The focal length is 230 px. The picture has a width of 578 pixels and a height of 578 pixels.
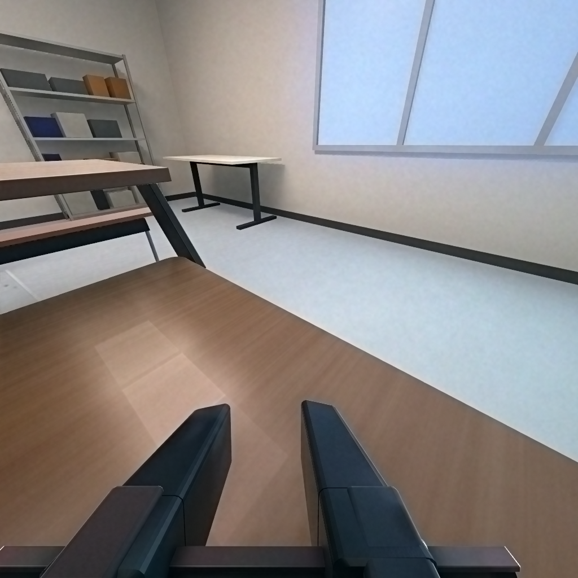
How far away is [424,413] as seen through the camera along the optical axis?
0.512 feet

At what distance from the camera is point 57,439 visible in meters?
0.143

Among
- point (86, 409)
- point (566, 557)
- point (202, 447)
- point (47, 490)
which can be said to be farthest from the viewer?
point (86, 409)

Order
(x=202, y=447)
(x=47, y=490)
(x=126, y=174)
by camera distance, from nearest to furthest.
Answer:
(x=202, y=447)
(x=47, y=490)
(x=126, y=174)

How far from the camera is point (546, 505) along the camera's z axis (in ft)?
0.382

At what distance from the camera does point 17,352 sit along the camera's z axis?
203 millimetres

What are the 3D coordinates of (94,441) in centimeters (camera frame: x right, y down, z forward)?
(-11.9, 9.3, 14.3)

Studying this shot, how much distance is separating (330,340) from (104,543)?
0.189 meters

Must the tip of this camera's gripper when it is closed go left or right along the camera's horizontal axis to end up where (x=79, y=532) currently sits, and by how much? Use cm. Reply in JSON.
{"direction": "left", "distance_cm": 2.8}

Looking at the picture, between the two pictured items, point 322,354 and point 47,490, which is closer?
point 47,490

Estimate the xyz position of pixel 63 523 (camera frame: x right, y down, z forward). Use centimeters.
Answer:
(-10.8, 11.3, 11.2)

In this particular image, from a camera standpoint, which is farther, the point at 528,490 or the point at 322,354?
the point at 322,354

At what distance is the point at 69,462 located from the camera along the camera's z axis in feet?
0.437

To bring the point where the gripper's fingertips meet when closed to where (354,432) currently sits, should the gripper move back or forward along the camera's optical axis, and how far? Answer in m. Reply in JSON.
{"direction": "forward", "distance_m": 0.064}

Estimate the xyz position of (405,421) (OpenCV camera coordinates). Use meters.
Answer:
(0.076, 0.086, 0.151)

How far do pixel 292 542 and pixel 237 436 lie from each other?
0.056m

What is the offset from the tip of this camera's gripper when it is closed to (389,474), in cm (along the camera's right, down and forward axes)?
(6.3, 4.8, 4.5)

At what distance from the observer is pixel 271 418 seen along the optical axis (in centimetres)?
15.4

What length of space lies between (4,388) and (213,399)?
0.159 m

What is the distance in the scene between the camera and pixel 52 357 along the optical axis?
0.198 metres

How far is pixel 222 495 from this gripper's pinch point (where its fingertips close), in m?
0.071

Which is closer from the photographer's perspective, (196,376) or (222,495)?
(222,495)

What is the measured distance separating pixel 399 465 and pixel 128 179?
35.8 cm

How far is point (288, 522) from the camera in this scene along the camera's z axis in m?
0.112

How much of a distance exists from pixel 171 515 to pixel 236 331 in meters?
0.182

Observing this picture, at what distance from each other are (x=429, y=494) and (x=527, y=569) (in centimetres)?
3.8

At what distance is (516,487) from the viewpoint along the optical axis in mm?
123
